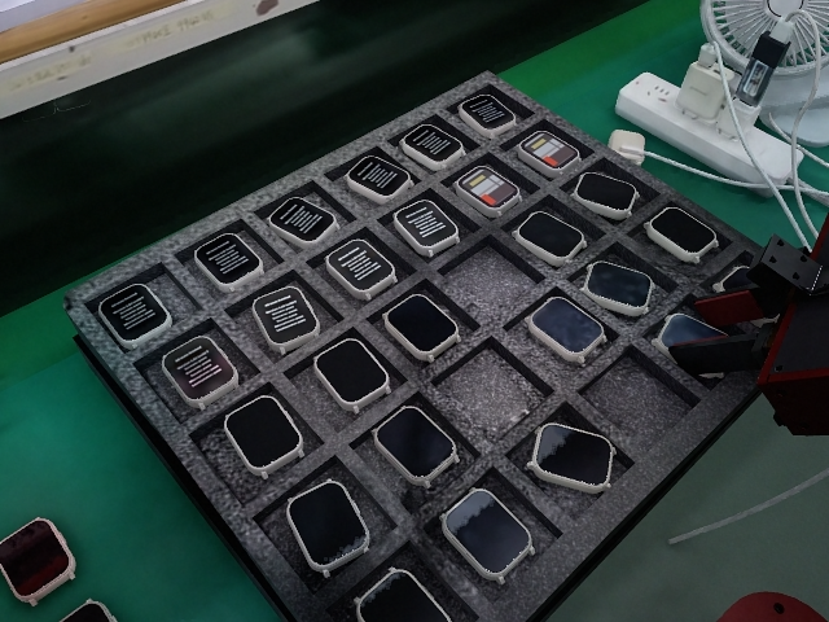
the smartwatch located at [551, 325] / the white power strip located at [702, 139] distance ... 331 mm
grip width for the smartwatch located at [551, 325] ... 48 mm
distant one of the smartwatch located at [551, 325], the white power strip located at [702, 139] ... The white power strip
